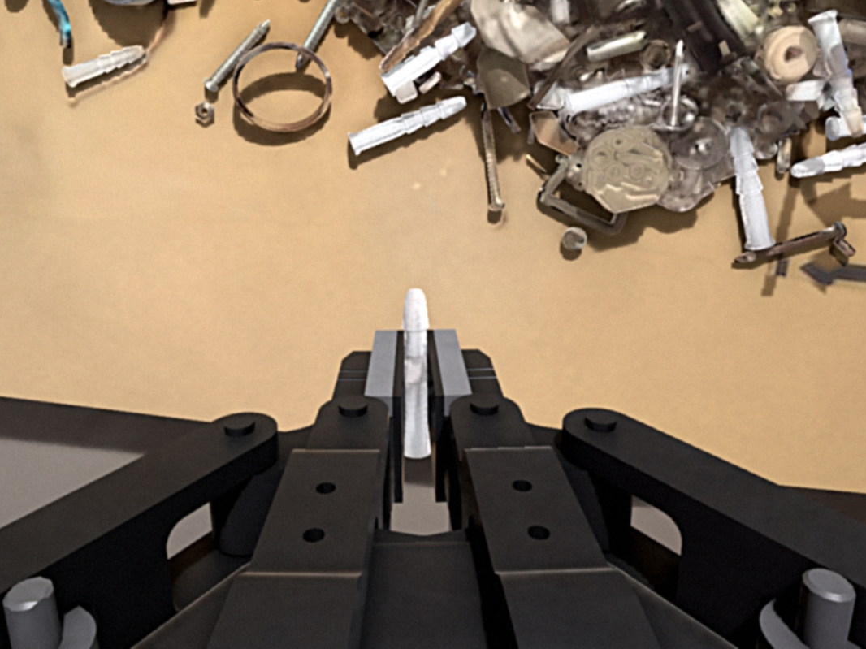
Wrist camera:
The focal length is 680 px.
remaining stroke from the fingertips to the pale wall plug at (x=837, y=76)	6 cm
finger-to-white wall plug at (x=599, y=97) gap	11 cm
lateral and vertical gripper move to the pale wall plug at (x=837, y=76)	right by 12 cm; up by 7 cm
